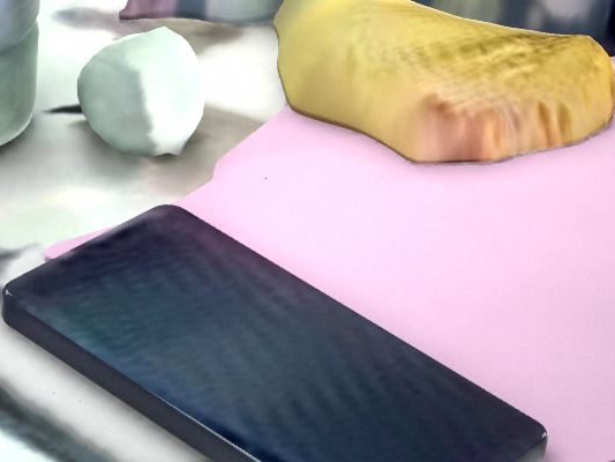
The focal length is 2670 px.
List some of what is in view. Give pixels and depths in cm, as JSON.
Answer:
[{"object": "dark phone", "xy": [130, 329], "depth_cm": 85.4}]

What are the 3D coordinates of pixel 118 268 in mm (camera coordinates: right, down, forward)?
(-63, 12, 881)

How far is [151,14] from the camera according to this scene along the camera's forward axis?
104.1cm

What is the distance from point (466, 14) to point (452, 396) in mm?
248

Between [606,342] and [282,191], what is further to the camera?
[282,191]

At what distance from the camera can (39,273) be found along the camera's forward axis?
875 mm

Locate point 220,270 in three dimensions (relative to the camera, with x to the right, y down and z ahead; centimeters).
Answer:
(-2.9, 1.3, 88.5)

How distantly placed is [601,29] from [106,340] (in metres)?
0.287

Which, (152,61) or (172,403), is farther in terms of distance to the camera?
(152,61)

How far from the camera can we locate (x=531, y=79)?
984mm

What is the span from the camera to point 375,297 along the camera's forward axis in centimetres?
89.8

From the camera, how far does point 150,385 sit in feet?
2.727

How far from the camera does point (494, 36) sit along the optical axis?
99.7 centimetres

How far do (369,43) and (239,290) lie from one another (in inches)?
5.74

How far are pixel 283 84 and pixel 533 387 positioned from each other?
0.631 ft

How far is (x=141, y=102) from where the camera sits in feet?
3.064

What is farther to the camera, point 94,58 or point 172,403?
point 94,58

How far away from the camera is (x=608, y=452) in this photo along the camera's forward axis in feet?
2.757
